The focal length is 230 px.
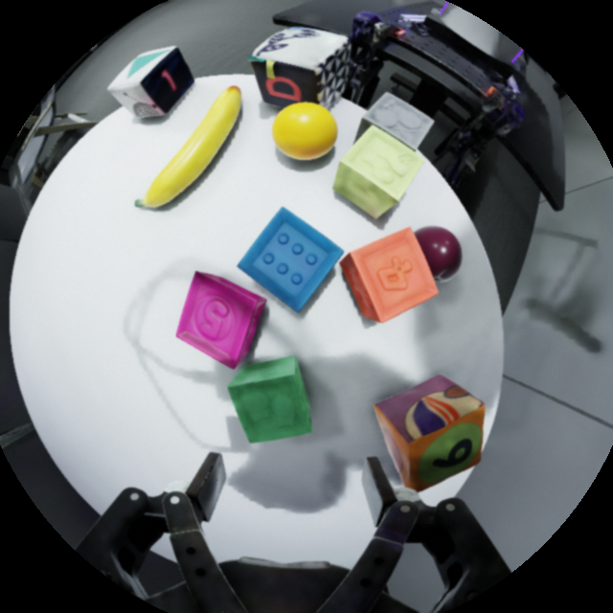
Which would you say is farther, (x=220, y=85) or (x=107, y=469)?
(x=107, y=469)

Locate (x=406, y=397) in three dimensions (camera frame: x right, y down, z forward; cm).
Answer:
(9.3, 8.4, 19.1)

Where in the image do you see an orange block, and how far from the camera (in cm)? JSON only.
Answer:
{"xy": [397, 271], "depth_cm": 15.7}

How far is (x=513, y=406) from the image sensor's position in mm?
602

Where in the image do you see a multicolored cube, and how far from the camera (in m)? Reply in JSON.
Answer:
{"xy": [431, 433], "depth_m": 0.138}

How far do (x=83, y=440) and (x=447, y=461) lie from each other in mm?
538

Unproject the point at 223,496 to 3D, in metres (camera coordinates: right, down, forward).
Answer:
(-0.113, 0.259, 0.227)

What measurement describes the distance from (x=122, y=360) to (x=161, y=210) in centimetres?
18.4

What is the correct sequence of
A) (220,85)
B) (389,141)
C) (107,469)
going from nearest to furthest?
1. (389,141)
2. (220,85)
3. (107,469)

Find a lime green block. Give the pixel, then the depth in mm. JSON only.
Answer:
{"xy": [370, 179], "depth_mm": 151}

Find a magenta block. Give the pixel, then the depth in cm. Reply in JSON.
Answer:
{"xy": [215, 322], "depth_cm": 16.0}

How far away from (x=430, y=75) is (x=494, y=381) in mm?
428

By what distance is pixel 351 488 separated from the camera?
22.4cm

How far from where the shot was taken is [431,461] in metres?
0.137

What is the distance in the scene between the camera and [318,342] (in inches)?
8.36

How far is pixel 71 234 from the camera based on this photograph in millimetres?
205

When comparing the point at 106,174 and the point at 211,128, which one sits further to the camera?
the point at 106,174

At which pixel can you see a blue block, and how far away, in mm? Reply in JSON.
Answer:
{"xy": [292, 273], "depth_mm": 160}

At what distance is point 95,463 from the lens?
23.0 centimetres

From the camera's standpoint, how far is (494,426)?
0.634 metres

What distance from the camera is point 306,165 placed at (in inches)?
7.93

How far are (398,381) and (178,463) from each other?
29.3 centimetres

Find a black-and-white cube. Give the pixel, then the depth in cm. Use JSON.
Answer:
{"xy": [160, 100], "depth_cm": 16.1}
